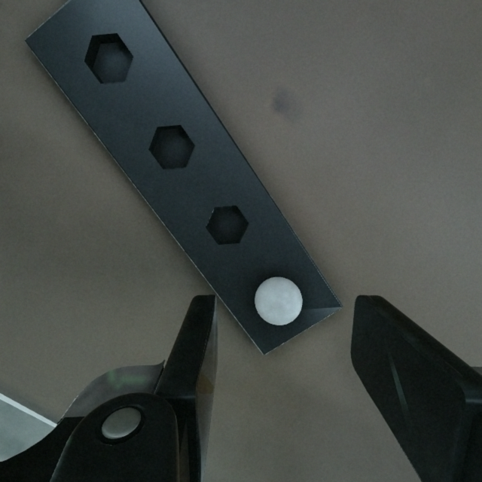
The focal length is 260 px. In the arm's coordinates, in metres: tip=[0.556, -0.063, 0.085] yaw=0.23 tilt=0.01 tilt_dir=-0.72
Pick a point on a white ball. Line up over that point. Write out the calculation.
White ball: pixel (282, 293)
Going straight down, the gripper lands at: (271, 288)
Gap right in the picture ≈ 0.004 m
Gap up in the picture ≈ -0.002 m
Picture right, in the arm's axes = (cos(yaw), sin(yaw)) = (cos(0.23), sin(0.23)) = (0.974, 0.228)
Picture up, in the arm's axes = (-sin(yaw), cos(yaw)) = (-0.228, 0.974)
Move = gap right × picture right + gap up × picture up = 0.004 × (0.974, 0.228) + (-0.002) × (-0.228, 0.974) = (0.004, -0.001) m
Target = tip + move = (0.556, -0.063) + (0.004, -0.001) = (0.560, -0.064) m
Length of the move = √(0.004² + (-0.001)²) = 0.004 m
Lined up before moving (within 0.02 m)? 0.004 < 0.02, so yes
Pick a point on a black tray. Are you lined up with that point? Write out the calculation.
Black tray: pixel (235, 230)
Going straight down, the gripper lands at: (271, 288)
Gap right in the picture ≈ -0.015 m
Gap up in the picture ≈ 0.020 m
Picture right, in the arm's axes = (cos(yaw), sin(yaw)) = (cos(0.23), sin(0.23)) = (0.974, 0.228)
Picture up, in the arm's axes = (-sin(yaw), cos(yaw)) = (-0.228, 0.974)
Move = gap right × picture right + gap up × picture up = -0.015 × (0.974, 0.228) + 0.020 × (-0.228, 0.974) = (-0.019, 0.016) m
Target = tip + move = (0.556, -0.063) + (-0.019, 0.016) = (0.537, -0.047) m
Length of the move = √((-0.019)² + 0.016²) = 0.025 m
Lined up (within 0.02 m)? 0.025 ≥ 0.02, so no
